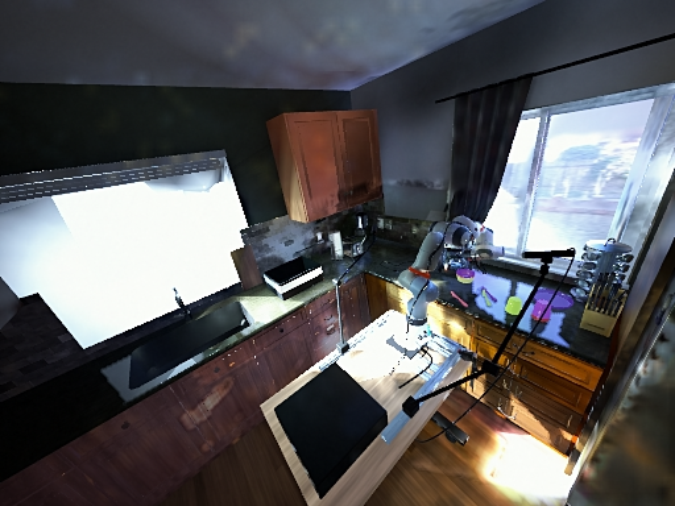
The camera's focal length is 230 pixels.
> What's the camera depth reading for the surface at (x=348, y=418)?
around 0.95m
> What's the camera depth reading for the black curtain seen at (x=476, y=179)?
around 1.65m
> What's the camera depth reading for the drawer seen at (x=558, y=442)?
around 1.32m
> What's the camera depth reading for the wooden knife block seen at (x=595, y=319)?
around 1.11m
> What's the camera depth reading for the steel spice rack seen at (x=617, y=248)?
around 1.17m
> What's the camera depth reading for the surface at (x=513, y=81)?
around 1.30m
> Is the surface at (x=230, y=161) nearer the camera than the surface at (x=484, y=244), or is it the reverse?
the surface at (x=484, y=244)
